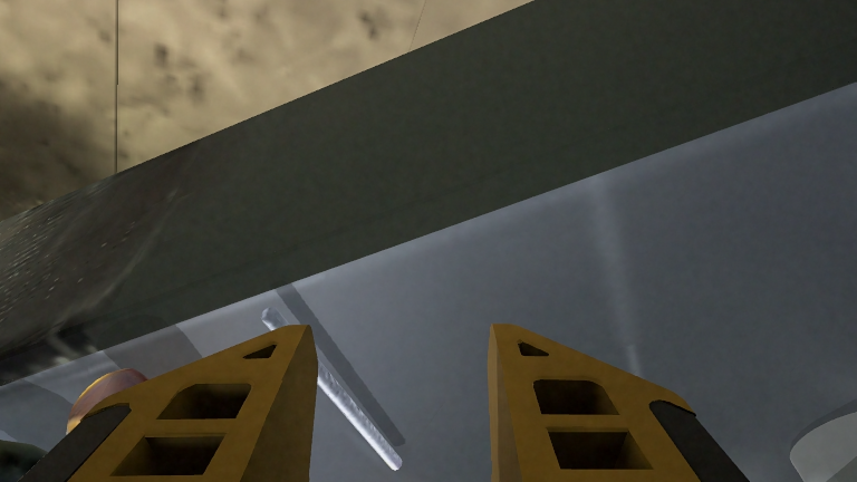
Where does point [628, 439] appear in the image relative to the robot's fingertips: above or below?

Point [628, 439] appears below the robot's fingertips in the image.

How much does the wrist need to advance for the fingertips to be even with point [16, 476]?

Point [16, 476]: 3.0 centimeters.

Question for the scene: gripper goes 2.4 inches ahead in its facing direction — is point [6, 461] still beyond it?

No

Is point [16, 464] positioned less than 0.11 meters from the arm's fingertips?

No

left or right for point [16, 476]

Point [16, 476]? left.

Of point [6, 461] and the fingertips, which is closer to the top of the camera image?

The fingertips are closer to the top edge than point [6, 461].

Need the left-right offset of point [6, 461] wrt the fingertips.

Maybe 15.2 centimeters left.

